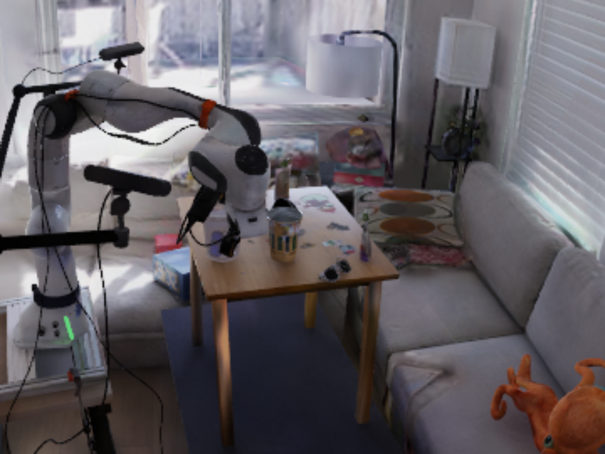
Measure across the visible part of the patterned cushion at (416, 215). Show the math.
Physical size ~ 49.0 cm
Edges: (354, 213), (461, 217)
Size in the image = sqrt((461 - 354)**2 + (217 - 213)**2) = 107 px
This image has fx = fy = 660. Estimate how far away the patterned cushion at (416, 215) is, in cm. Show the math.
Depth = focal length * physical size / size in the image = 660 * 49.0 / 107 = 302.2 cm
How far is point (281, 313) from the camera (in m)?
2.51
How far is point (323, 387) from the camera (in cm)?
215.3
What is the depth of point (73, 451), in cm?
237.1
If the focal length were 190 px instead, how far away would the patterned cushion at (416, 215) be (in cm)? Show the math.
Depth = focal length * physical size / size in the image = 190 * 49.0 / 107 = 87.0 cm
